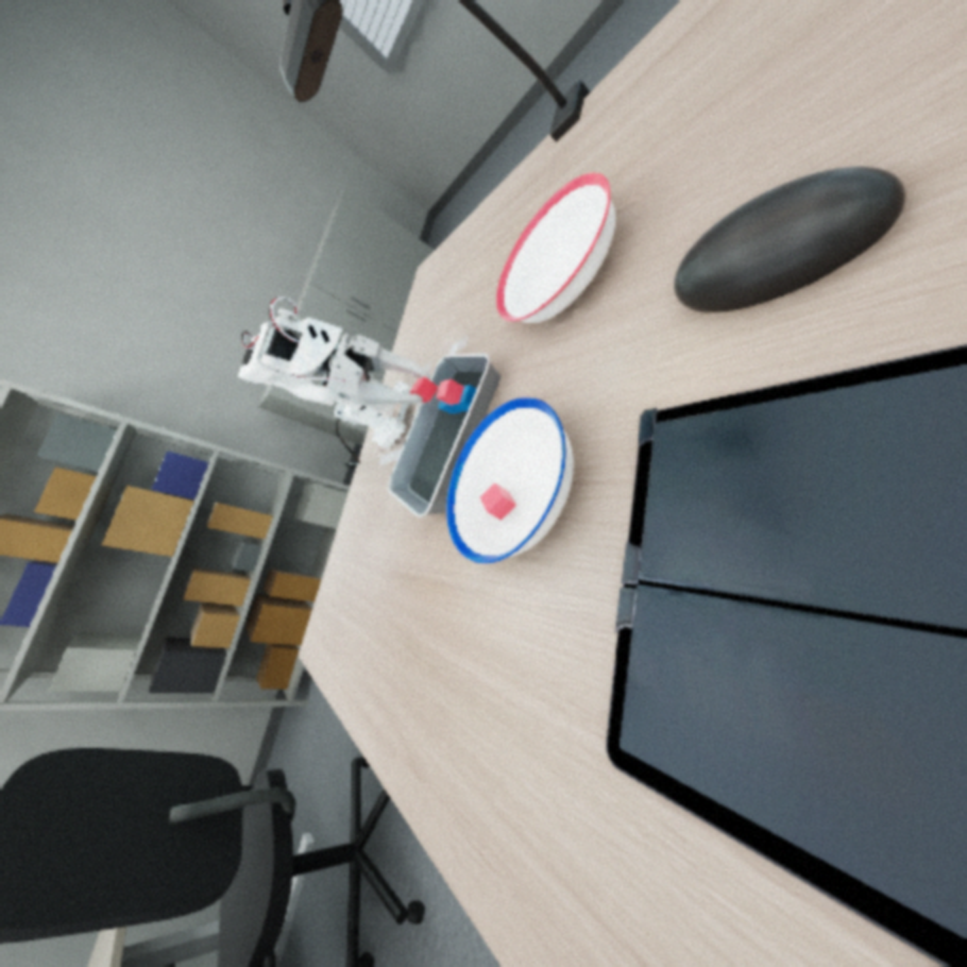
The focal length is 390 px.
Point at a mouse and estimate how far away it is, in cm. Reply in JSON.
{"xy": [728, 271], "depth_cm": 22.5}
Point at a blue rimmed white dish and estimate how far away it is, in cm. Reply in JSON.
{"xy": [503, 442], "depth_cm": 37.1}
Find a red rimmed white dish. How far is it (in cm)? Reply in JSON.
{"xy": [533, 293], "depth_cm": 42.3}
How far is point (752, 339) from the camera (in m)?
0.230
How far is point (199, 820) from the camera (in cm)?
111.2
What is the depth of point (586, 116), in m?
0.467
